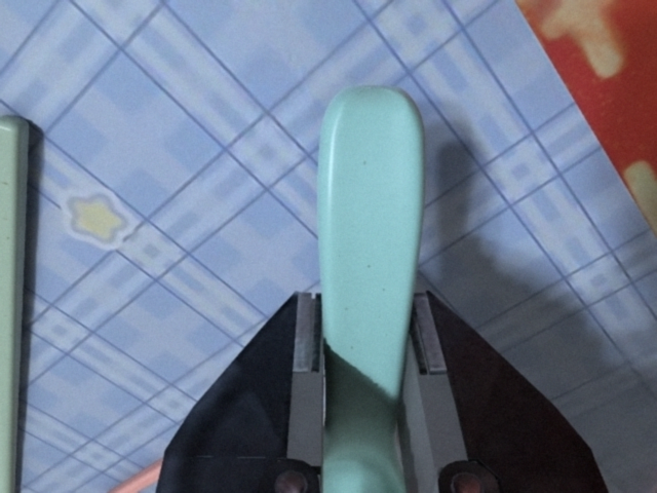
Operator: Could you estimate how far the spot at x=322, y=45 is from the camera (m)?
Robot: 0.128 metres
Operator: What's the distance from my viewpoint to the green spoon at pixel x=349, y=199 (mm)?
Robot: 80 millimetres
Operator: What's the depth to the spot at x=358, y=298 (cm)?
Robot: 8.5 centimetres
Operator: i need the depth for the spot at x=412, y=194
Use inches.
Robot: 3.1 inches
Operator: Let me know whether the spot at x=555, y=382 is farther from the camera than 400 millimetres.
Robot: No
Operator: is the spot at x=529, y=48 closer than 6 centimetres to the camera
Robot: No
